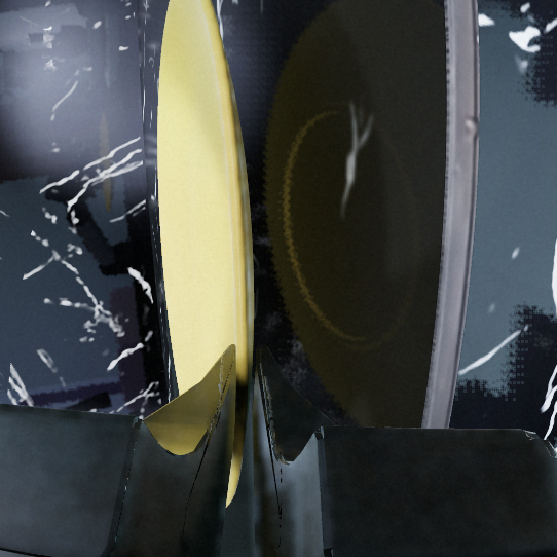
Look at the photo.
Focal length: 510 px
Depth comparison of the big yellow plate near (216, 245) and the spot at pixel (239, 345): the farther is the big yellow plate near (216, 245).
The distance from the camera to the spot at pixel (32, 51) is 57.2 centimetres.
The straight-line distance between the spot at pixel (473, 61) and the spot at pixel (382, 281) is 7.0 centimetres.
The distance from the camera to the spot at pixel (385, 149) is 14.3 centimetres.
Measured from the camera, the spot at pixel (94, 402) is 72.6 centimetres away.
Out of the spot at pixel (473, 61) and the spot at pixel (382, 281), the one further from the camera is the spot at pixel (382, 281).
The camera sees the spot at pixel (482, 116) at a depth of 11.9 centimetres.
